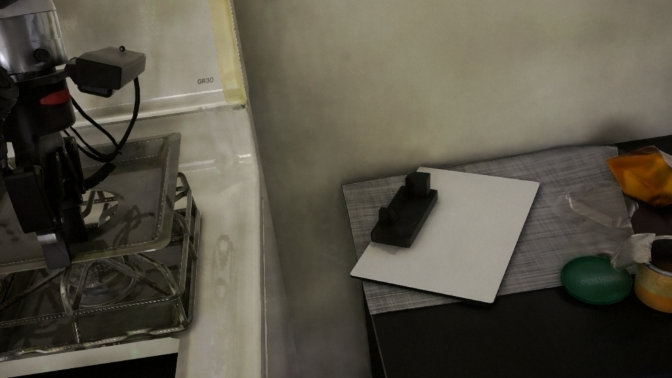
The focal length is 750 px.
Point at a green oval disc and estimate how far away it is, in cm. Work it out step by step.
Position in the image: (594, 273)
Endpoints: (561, 273), (631, 287)
Size in the image = √((631 − 561)² + (287 − 273)²) = 71 px
True size ≈ 8.9 cm
Depth = focal length × true size ÷ size in the image = 750 × 8.9 ÷ 71 = 94.0 cm
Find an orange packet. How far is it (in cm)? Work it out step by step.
Position in the image: (653, 186)
Endpoints: (636, 149), (656, 207)
Size in the image = √((656 − 636)² + (207 − 149)²) = 61 px
True size ≈ 9.2 cm
Depth = focal length × true size ÷ size in the image = 750 × 9.2 ÷ 61 = 113.1 cm
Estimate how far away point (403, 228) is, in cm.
109.1
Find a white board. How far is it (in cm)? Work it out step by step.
Position in the image: (471, 252)
Endpoints: (378, 216), (517, 244)
Size in the image = √((517 − 378)² + (244 − 216)²) = 142 px
True size ≈ 20.3 cm
Depth = focal length × true size ÷ size in the image = 750 × 20.3 ÷ 142 = 107.2 cm
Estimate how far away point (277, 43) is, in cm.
113.3
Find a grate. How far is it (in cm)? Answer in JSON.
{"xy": [182, 283], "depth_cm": 74.5}
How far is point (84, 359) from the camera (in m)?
0.747
